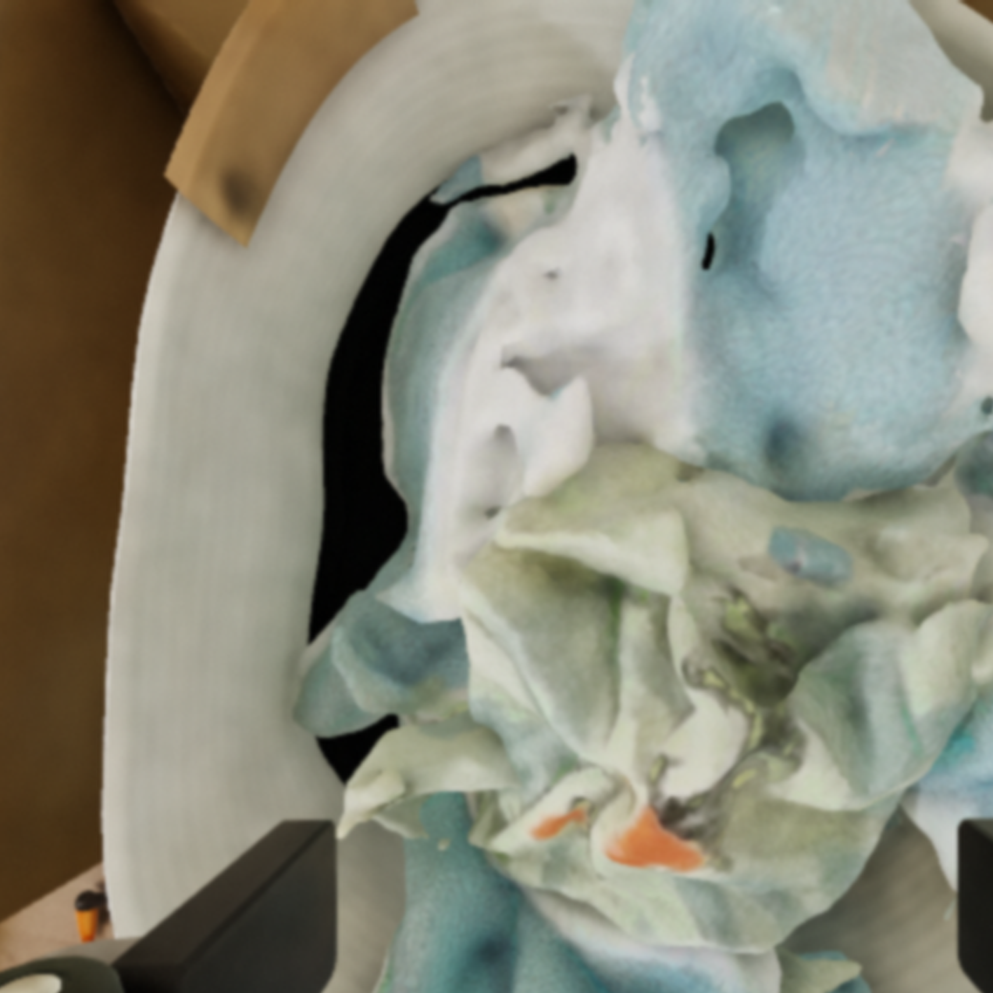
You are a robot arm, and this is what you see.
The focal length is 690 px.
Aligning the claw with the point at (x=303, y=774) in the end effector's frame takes 14.4 centimeters left and 5.0 centimeters down.
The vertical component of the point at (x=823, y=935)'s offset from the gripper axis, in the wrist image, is 10.4 centimeters down.
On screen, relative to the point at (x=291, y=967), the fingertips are higher.
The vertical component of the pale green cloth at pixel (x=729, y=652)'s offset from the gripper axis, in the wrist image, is 1.8 centimeters up.
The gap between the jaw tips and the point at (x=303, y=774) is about 26.3 centimeters.
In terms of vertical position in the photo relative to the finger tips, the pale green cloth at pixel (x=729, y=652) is further up.
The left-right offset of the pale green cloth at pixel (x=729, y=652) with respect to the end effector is 3.6 centimeters right.
